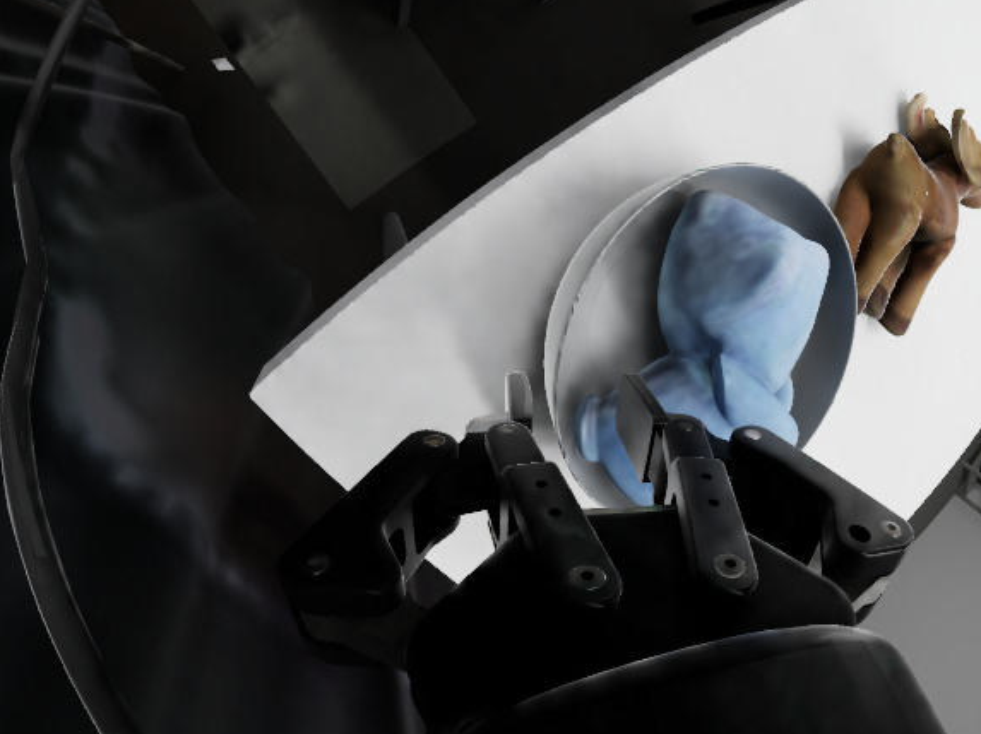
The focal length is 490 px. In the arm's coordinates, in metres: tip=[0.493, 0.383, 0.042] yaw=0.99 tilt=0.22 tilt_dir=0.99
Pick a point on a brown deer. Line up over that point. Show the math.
Brown deer: pixel (889, 194)
Going straight down, the gripper lands at: (548, 366)
Error right in the image ≈ 0.218 m
Error up in the image ≈ 0.088 m
Image right, in the arm's axes = (cos(yaw), sin(yaw)) = (cos(0.99), sin(0.99)) = (0.549, 0.836)
Image up, in the arm's axes = (-sin(yaw), cos(yaw)) = (-0.836, 0.549)
Move = error right · image right + error up · image up = 0.218 · (0.549, 0.836) + 0.088 · (-0.836, 0.549) = (0.046, 0.231) m
New position = tip + move = (0.493, 0.383) + (0.046, 0.231) = (0.539, 0.614) m
Length of the move = √(0.046² + 0.231²) = 0.236 m
Already lined up (within 0.02 m)? 0.236 ≥ 0.02, so no
